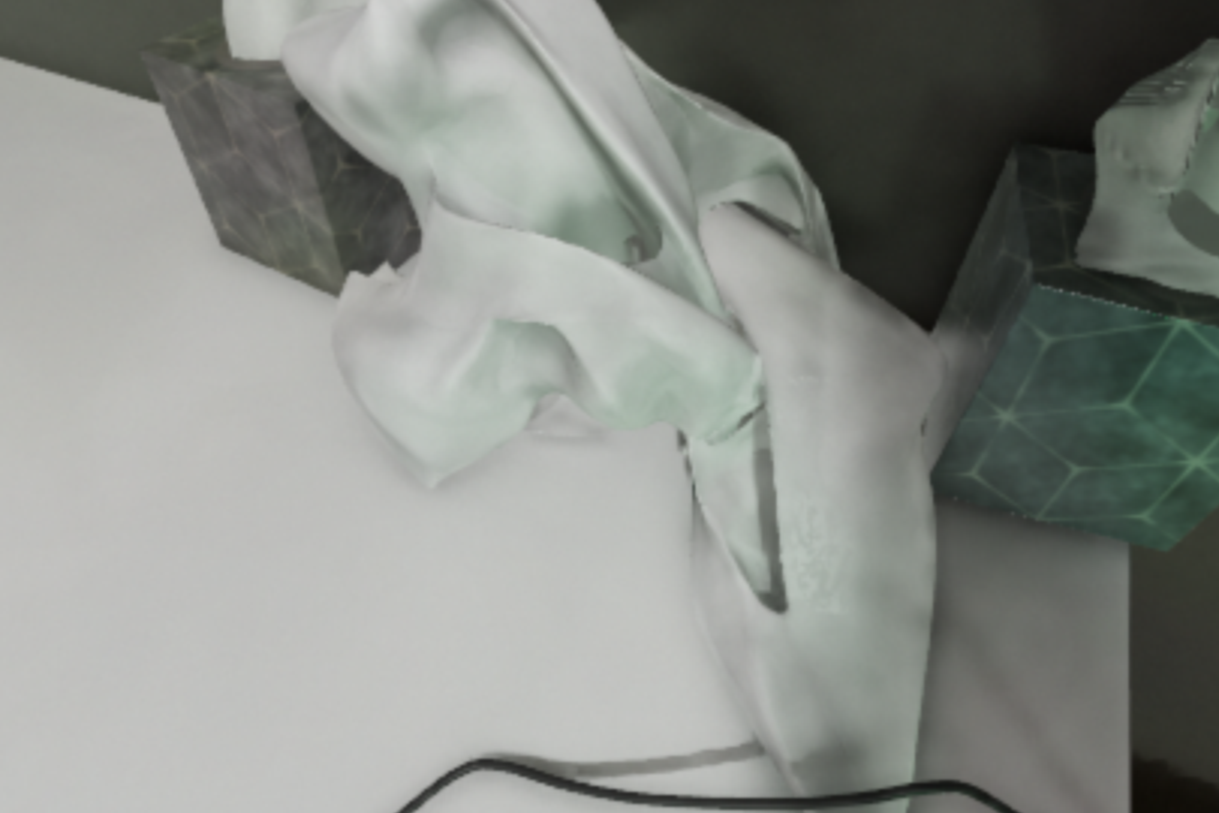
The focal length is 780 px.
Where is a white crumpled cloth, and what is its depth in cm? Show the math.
Pixel: (796, 528)
Edge pixels: (283, 44), (933, 589)
Size in pixels = √((933 − 283)² + (589 − 44)²) = 848 px
Actual size ≈ 34.4 cm
Depth = focal length × actual size ÷ size in pixels = 780 × 34.4 ÷ 848 = 31.6 cm
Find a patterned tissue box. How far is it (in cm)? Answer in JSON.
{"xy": [1115, 426], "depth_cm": 31.3}
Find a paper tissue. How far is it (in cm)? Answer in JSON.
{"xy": [1202, 182], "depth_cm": 29.8}
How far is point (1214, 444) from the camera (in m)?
0.30
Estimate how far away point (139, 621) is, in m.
0.33
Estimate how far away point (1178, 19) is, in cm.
31.8
